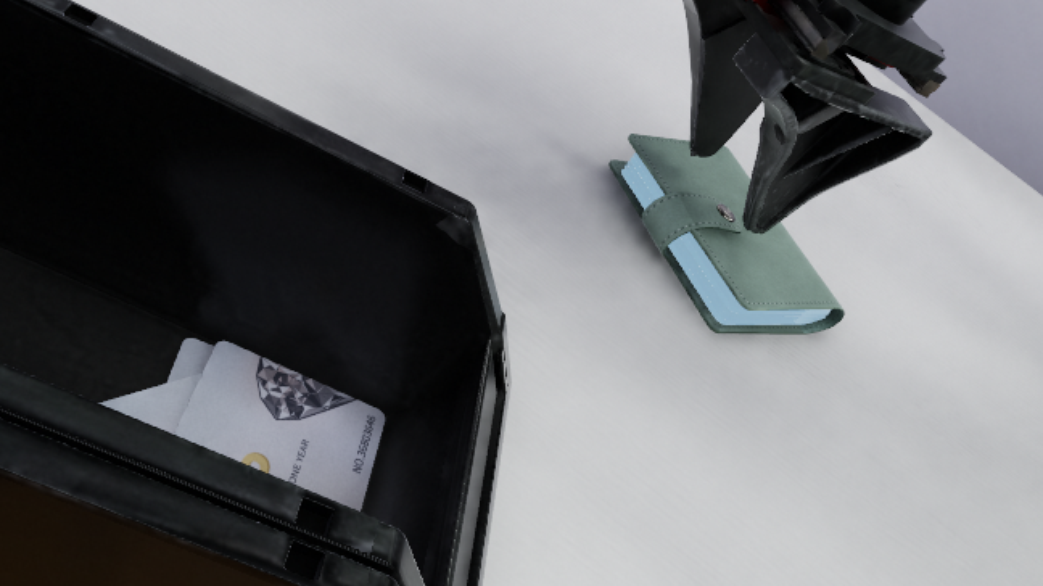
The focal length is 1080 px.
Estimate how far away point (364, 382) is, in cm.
32.1
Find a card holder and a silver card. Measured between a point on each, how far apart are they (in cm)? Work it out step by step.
Card holder: pixel (675, 198), depth ~ 47.0 cm
Silver card: pixel (193, 350), depth ~ 30.9 cm
Difference across the image ~ 17.7 cm
Depth difference = 47.0 - 30.9 = 16.1 cm
Distance = sqrt(difference across the image**2 + depth difference**2) = sqrt(17.7**2 + 16.1**2) = 23.9 cm
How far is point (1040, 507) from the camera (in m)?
0.495
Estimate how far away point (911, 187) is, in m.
0.677
